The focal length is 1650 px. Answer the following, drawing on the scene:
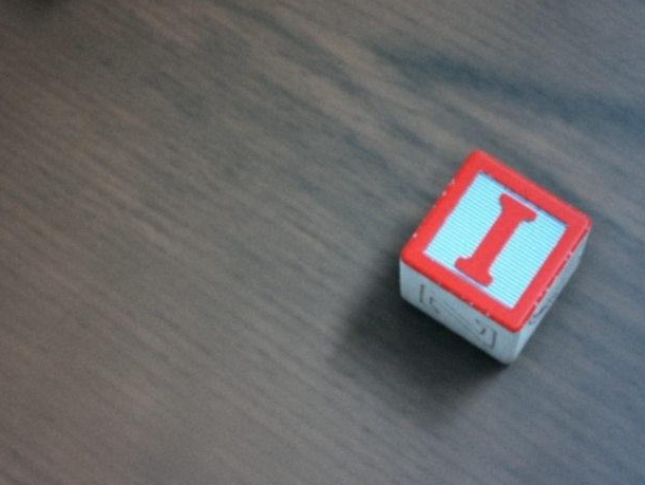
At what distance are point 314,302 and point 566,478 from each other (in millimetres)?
69

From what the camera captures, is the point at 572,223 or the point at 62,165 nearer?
the point at 572,223

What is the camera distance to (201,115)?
39.7 centimetres

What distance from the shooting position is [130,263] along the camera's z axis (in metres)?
0.387

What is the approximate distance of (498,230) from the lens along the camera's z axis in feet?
1.157

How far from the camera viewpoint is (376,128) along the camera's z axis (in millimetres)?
393

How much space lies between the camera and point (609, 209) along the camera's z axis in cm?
38.5

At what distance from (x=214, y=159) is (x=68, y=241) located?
0.040 m

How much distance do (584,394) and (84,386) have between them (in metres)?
0.113

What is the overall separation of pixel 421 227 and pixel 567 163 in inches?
2.07

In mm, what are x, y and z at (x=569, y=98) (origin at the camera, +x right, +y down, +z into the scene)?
(59, -34, 393)

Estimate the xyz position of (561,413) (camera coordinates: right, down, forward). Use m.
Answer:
(0.053, 0.038, 0.371)

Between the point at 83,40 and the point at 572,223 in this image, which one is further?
the point at 83,40

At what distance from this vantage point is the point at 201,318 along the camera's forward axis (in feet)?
1.252

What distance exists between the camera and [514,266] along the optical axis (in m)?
0.351

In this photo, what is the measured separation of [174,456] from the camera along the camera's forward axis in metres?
0.373
